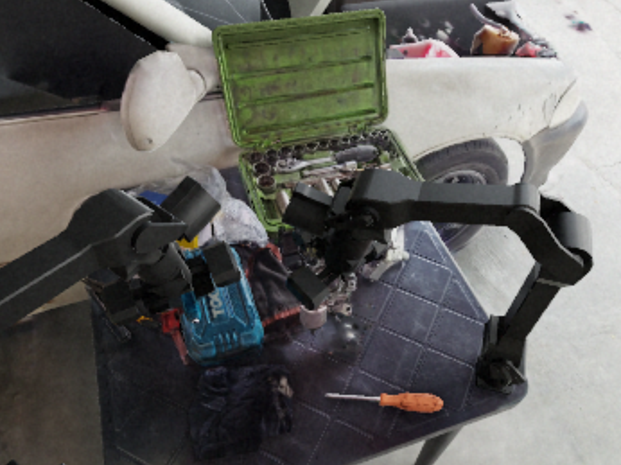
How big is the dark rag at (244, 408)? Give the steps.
Real size ≈ 17.0 cm
Edges: (188, 417), (290, 402)
Apparent size = √((290 - 188)² + (417 - 402)²) = 103 px
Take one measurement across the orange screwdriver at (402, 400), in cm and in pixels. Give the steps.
Real size ≈ 19.3 cm
Edges: (332, 394), (443, 404)
Apparent size = √((443 - 332)² + (404 - 394)²) = 111 px
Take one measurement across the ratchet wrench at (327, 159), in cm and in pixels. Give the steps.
Real size ≈ 25.4 cm
Edges: (276, 168), (378, 151)
Apparent size = √((378 - 276)² + (168 - 151)²) = 103 px
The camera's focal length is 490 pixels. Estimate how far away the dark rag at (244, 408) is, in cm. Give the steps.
Depth = focal length × real size / apparent size = 490 × 17.0 / 103 = 80.9 cm
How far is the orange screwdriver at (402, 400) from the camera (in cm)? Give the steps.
Depth = focal length × real size / apparent size = 490 × 19.3 / 111 = 85.2 cm
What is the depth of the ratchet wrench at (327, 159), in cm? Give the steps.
Depth = focal length × real size / apparent size = 490 × 25.4 / 103 = 120.8 cm
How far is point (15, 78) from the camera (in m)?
0.95
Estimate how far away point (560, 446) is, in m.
1.53
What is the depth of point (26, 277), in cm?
45.7
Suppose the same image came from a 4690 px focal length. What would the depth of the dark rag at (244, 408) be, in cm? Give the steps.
Depth = focal length × real size / apparent size = 4690 × 17.0 / 103 = 774.1 cm
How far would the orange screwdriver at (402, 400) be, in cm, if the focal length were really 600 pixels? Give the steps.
Depth = focal length × real size / apparent size = 600 × 19.3 / 111 = 104.3 cm
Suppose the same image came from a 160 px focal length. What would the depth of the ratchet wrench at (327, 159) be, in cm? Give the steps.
Depth = focal length × real size / apparent size = 160 × 25.4 / 103 = 39.5 cm
